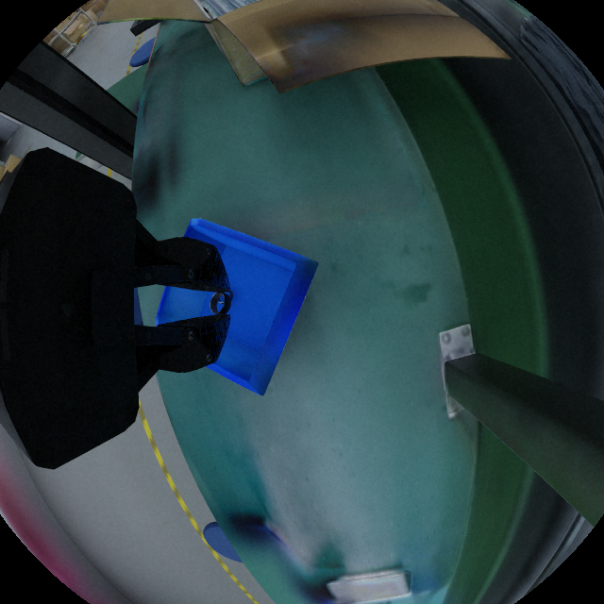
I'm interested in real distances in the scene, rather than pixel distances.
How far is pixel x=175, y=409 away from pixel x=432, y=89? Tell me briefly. distance from pixel x=175, y=409 to pixel x=432, y=89 is roughly 58.0 cm
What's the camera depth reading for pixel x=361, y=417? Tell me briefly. The range from the camera to pixel x=361, y=417 is 25.1 cm.
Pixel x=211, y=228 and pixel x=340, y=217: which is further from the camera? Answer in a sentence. Between pixel x=211, y=228 and pixel x=340, y=217, the object deeper in the scene is pixel x=340, y=217.
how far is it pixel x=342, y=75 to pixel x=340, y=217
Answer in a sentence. The direct distance between pixel x=342, y=75 and pixel x=340, y=217 works out to 22.3 cm.
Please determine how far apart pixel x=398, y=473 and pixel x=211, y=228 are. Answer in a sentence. Measured point to point, pixel x=398, y=473 and pixel x=211, y=228 are 33.5 cm apart.
